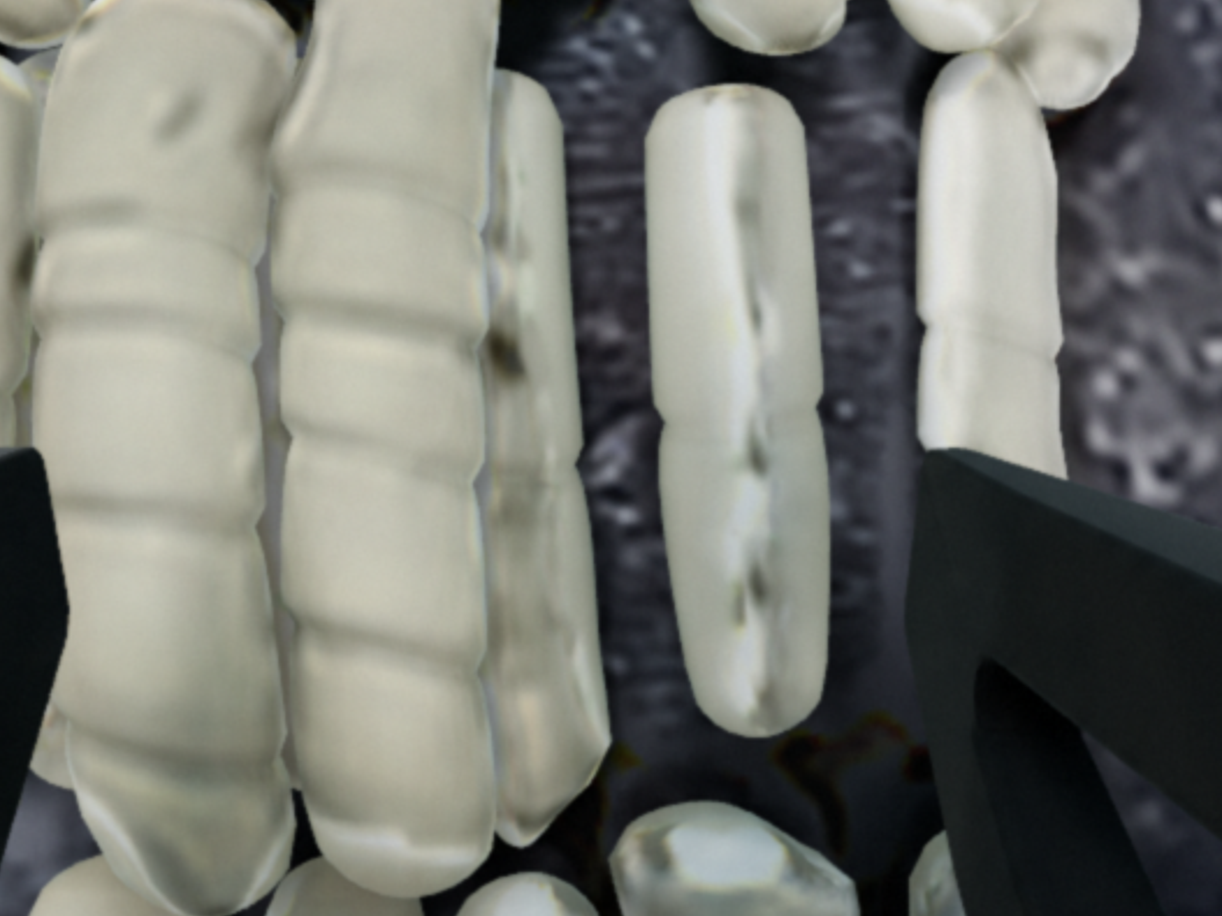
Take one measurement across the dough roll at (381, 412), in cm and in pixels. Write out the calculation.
Physical size ≈ 2.0 cm
Edges: (280, 412), (484, 413)
Size in the image = √((484 − 280)² + (413 − 412)²) = 204 px
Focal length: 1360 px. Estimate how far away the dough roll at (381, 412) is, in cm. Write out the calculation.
Distance from the camera = focal length × physical size ÷ size in the image = 1360 × 2.0 ÷ 204 = 13.3 cm
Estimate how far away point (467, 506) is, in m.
0.13
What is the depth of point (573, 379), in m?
0.16
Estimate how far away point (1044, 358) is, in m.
0.16
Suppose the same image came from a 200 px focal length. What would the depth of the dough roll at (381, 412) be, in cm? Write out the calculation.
Distance from the camera = focal length × physical size ÷ size in the image = 200 × 2.0 ÷ 204 = 2.0 cm
